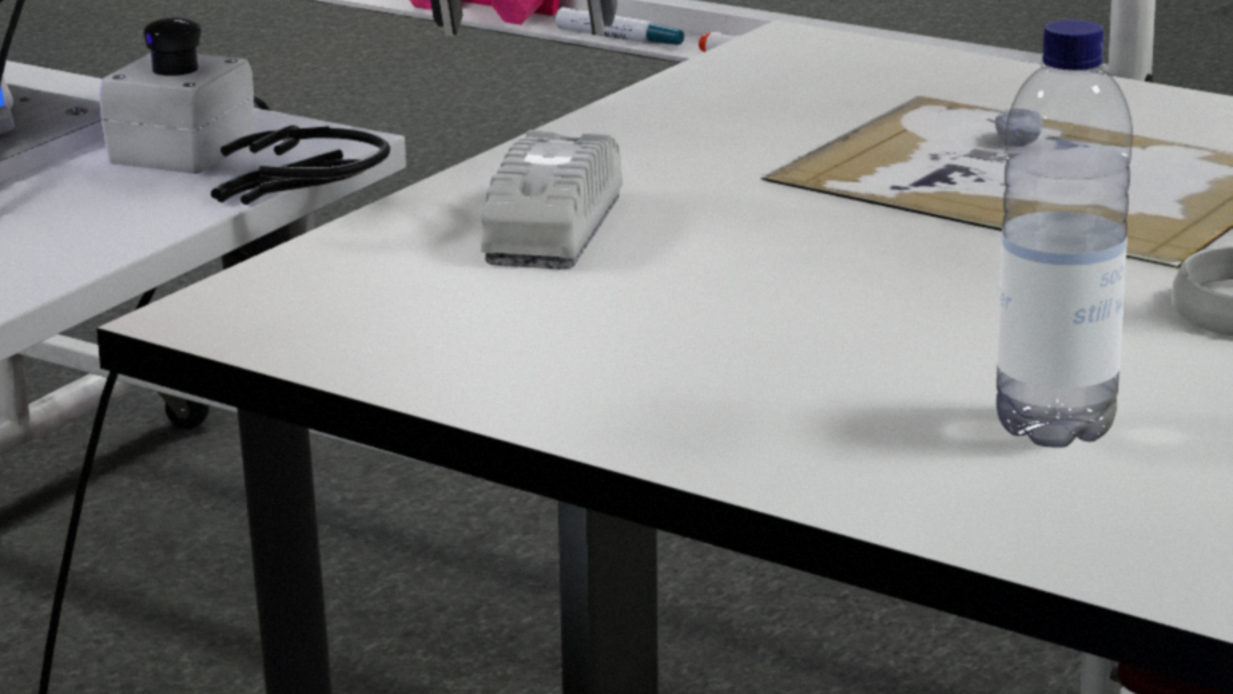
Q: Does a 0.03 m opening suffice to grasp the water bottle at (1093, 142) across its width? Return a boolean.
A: False
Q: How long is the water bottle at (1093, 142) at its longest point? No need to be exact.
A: Around 0.2 m, longest side.
